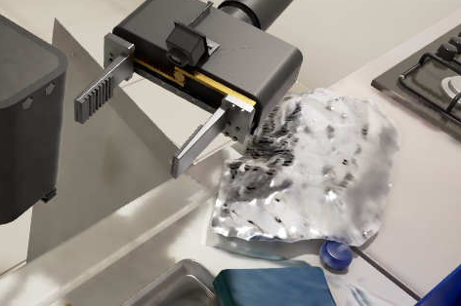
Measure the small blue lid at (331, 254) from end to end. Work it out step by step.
Actual size ≈ 3.5 cm
Endpoints: (319, 251), (352, 260)
Size in pixels = √((352 - 319)² + (260 - 251)²) = 34 px
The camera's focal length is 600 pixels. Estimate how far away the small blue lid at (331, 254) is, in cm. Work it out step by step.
Depth = focal length · actual size / size in pixels = 600 · 3.5 / 34 = 61.8 cm
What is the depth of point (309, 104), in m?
0.81
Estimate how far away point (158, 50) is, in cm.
48.6
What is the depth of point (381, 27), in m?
2.24
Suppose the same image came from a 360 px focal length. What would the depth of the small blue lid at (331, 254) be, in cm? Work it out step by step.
Depth = focal length · actual size / size in pixels = 360 · 3.5 / 34 = 37.1 cm
